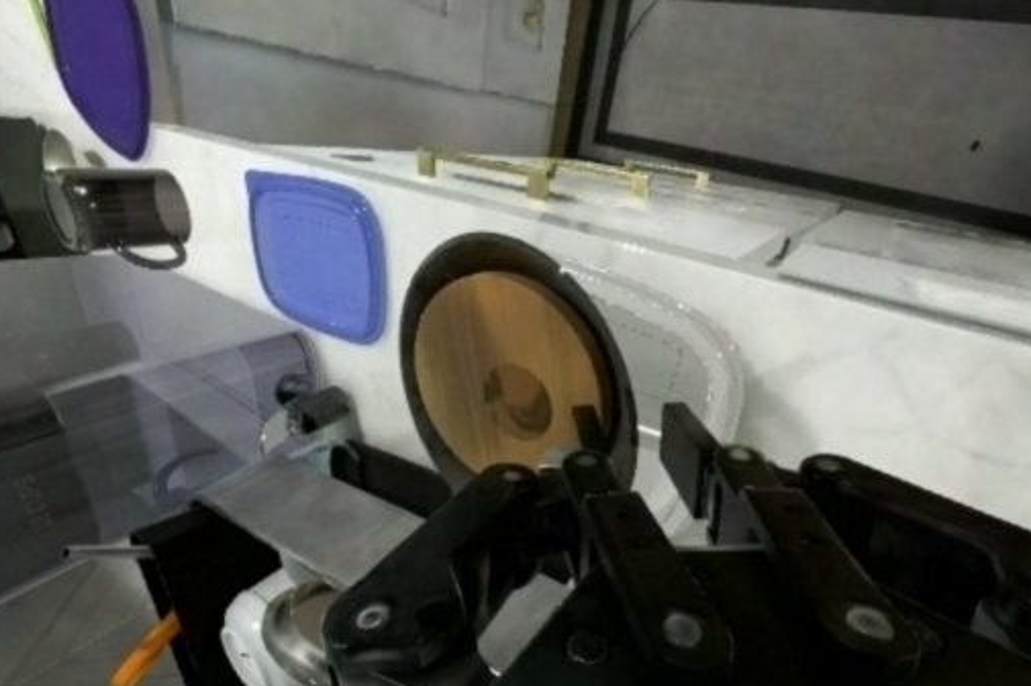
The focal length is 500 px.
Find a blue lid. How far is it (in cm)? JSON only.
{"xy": [290, 235], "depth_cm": 40.5}
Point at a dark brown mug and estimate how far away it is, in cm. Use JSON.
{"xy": [80, 199], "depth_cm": 41.9}
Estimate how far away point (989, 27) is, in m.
0.78
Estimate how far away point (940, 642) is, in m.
0.07
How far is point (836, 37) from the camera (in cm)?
88.4
